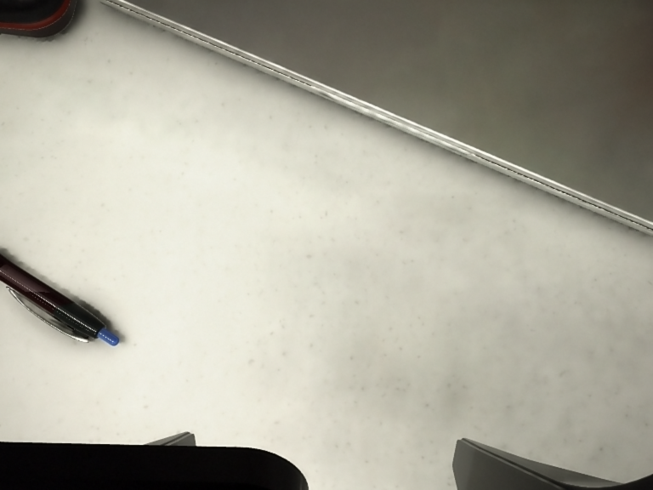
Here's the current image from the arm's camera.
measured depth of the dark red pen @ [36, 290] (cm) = 26
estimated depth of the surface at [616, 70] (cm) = 29
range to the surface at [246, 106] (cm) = 30
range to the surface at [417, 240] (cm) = 29
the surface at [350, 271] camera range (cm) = 28
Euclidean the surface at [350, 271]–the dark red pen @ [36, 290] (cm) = 15
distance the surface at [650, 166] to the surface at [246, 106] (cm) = 22
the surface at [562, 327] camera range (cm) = 28
